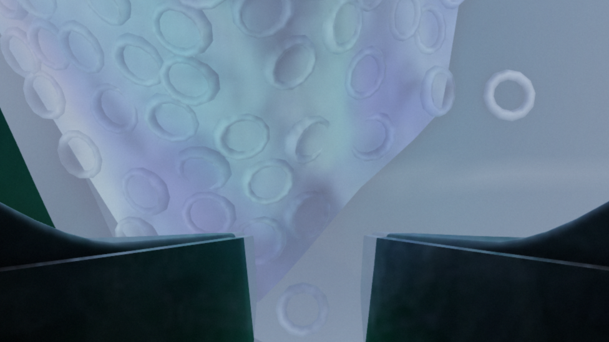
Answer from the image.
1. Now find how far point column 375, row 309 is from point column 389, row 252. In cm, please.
1.5
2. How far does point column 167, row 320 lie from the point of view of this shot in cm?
4.9
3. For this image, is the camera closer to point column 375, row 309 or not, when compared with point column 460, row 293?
No.
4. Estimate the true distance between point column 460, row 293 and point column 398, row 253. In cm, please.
2.2
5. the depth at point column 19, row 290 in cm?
2.6
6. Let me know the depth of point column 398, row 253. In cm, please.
6.7
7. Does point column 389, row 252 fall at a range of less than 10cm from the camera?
Yes.
